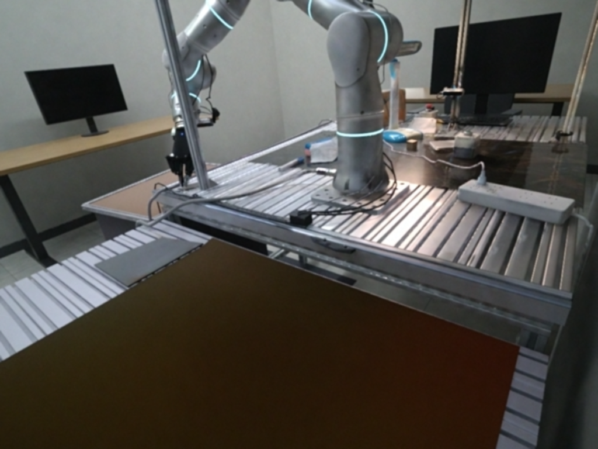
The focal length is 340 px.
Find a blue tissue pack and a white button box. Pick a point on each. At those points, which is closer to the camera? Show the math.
Blue tissue pack: pixel (323, 151), depth ≈ 133.7 cm
White button box: pixel (472, 144), depth ≈ 116.2 cm
Depths: 116.2 < 133.7
Closer to the camera: white button box
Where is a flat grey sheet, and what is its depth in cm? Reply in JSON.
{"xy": [145, 262], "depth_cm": 94.7}
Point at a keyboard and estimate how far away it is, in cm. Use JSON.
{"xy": [469, 120], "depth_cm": 164.4}
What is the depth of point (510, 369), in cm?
54.5
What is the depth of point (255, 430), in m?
0.50
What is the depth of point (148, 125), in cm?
280.0
